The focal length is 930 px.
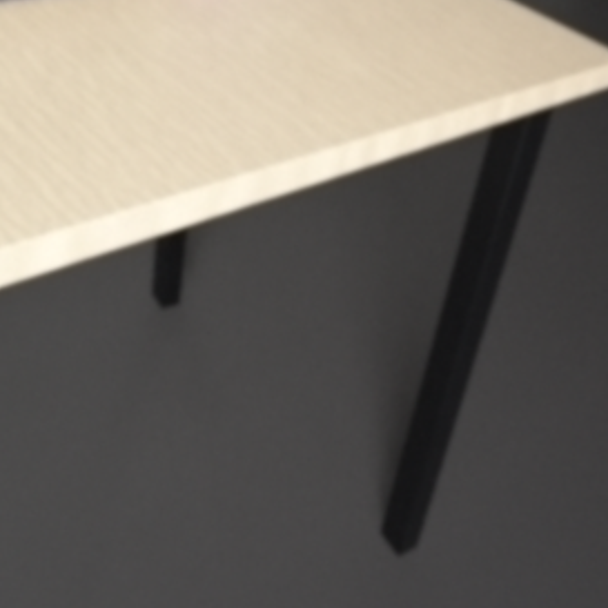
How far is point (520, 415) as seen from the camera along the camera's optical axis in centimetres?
153.1

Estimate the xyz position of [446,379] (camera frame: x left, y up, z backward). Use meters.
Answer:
(-0.167, -0.085, -1.101)

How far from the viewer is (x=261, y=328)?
1.609 meters

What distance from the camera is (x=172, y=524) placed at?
1.296 meters

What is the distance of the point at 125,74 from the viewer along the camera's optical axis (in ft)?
2.241

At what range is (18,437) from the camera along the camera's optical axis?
4.502 ft

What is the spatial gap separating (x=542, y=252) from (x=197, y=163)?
141.2 centimetres

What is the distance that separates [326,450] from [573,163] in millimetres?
1148

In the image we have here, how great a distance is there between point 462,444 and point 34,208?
1.042 meters

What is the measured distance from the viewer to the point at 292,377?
1.530 metres

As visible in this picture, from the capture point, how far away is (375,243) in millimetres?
1842

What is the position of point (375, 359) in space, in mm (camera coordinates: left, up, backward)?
(-121, -88, -1587)

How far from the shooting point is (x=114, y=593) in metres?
1.213

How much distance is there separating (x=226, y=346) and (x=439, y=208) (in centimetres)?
64.4

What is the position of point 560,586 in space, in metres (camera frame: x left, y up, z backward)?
(-0.345, -0.371, -1.297)

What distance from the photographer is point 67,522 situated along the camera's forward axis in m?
1.280

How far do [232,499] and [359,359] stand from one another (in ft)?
1.159
